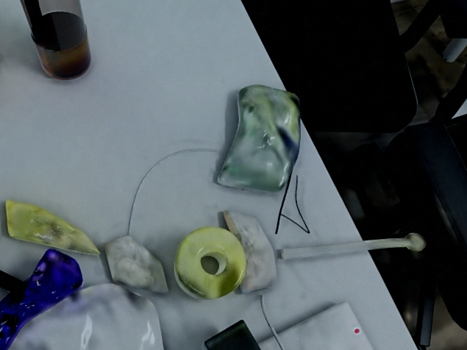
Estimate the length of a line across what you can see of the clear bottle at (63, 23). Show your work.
Physical span ≈ 6.6 cm
Edge pixels: (31, 31), (84, 19)
Span in pixels = √((84 - 31)² + (31 - 19)²) = 54 px
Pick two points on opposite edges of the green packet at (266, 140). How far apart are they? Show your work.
Physical span ≈ 9.0 cm
Edge pixels: (236, 133), (299, 148)
Span in pixels = √((299 - 236)² + (148 - 133)²) = 65 px
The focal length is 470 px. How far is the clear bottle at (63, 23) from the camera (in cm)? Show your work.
Depth = focal length × physical span / span in pixels = 470 × 6.6 / 54 = 57.4 cm
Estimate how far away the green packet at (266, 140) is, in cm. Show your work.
Depth = focal length × physical span / span in pixels = 470 × 9.0 / 65 = 65.1 cm
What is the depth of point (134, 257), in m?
0.566
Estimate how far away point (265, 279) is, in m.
0.588
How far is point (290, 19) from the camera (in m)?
1.155
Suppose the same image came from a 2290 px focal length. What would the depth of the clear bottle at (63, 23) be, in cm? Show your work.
Depth = focal length × physical span / span in pixels = 2290 × 6.6 / 54 = 279.9 cm
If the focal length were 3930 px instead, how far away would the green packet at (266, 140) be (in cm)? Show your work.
Depth = focal length × physical span / span in pixels = 3930 × 9.0 / 65 = 544.2 cm
